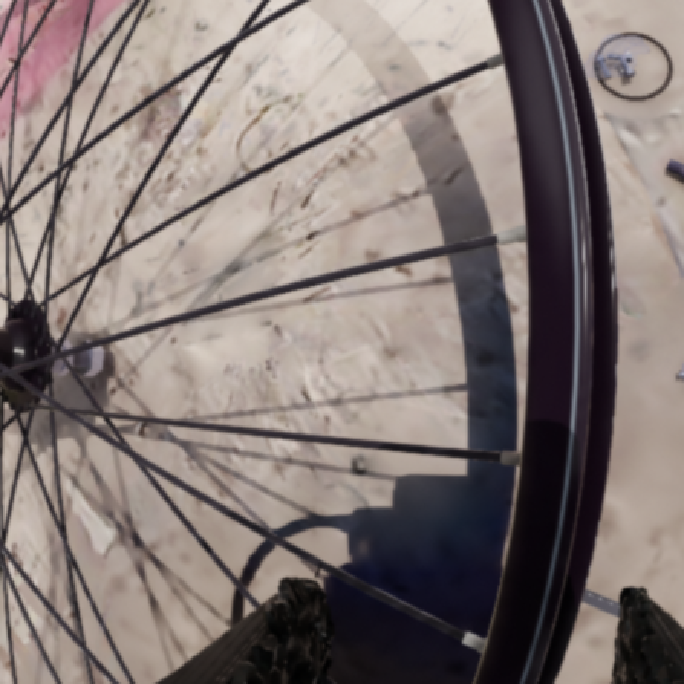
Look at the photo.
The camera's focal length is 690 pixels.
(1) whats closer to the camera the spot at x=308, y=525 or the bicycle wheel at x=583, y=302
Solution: The bicycle wheel at x=583, y=302 sits closer.
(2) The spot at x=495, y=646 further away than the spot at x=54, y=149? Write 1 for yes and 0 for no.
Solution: 0
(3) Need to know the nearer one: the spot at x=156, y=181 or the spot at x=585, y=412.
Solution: The spot at x=585, y=412 is closest.
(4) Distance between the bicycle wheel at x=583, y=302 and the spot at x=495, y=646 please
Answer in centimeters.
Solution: It's about 7.3 cm.
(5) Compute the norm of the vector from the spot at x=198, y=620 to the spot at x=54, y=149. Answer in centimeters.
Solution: It comes to 29.0 cm.
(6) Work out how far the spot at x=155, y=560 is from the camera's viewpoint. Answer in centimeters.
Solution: The depth is 35.5 cm.
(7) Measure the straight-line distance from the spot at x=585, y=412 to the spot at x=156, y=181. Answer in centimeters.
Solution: Looks like 30.9 cm.
